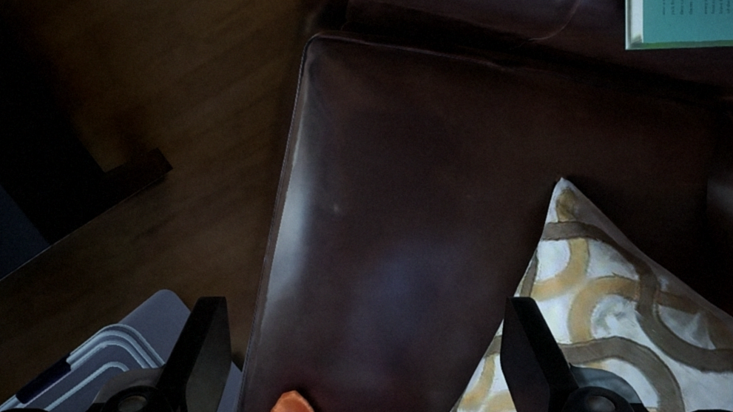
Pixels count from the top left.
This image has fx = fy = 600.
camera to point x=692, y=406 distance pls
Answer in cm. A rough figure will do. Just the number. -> 53
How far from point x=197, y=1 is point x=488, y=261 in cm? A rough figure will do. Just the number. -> 75
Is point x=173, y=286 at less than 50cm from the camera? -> No
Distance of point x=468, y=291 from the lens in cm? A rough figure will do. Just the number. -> 70
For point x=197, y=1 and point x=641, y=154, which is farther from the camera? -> point x=197, y=1
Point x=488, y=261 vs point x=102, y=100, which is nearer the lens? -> point x=488, y=261
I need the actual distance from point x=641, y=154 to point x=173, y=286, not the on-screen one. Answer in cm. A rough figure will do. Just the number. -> 93
